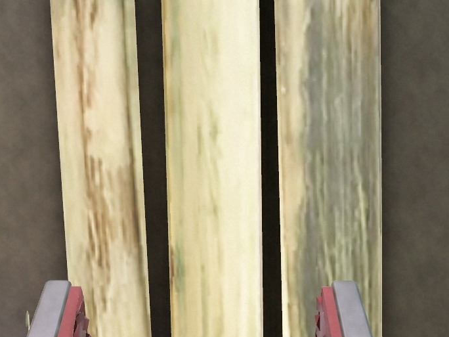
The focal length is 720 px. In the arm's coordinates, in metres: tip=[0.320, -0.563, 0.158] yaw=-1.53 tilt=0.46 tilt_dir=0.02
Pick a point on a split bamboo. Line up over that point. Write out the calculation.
Split bamboo: at (219, 154)
Where the gripper would land: (206, 227)
Error right in the image ≈ 0.004 m
Error up in the image ≈ 0.028 m
Image right, in the arm's axes = (cos(yaw), sin(yaw)) = (cos(-1.53), sin(-1.53)) = (0.041, -0.999)
Image up, in the arm's axes = (-sin(yaw), cos(yaw)) = (0.999, 0.041)
Move = error right × image right + error up × image up = 0.004 × (0.041, -0.999) + 0.028 × (0.999, 0.041) = (0.028, -0.003) m
New position = tip + move = (0.320, -0.563) + (0.028, -0.003) = (0.348, -0.566) m
Distance to move = √(0.028² + (-0.003)²) = 0.028 m
Lined up to begin with (within 0.02 m)? 0.028 ≥ 0.02, so no
